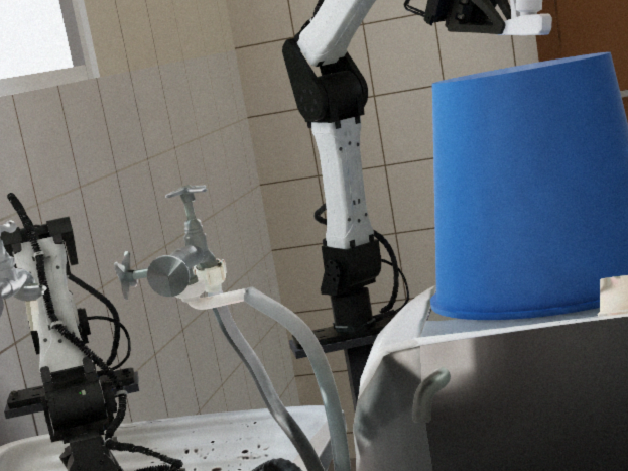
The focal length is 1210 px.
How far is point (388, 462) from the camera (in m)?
1.23
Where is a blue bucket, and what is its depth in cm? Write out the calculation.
Pixel: (513, 249)
Endpoints: (512, 66), (555, 314)
Apparent size = √((555 - 512)² + (314 - 66)²) = 252 px
True size ≈ 28.1 cm
Depth = focal length · true size / apparent size = 1210 · 28.1 / 252 = 134.9 cm
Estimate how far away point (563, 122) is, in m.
1.35
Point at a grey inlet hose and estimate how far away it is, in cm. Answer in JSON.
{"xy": [249, 295], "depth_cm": 123.7}
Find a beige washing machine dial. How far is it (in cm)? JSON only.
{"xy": [618, 300], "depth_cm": 120.8}
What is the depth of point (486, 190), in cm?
137.9
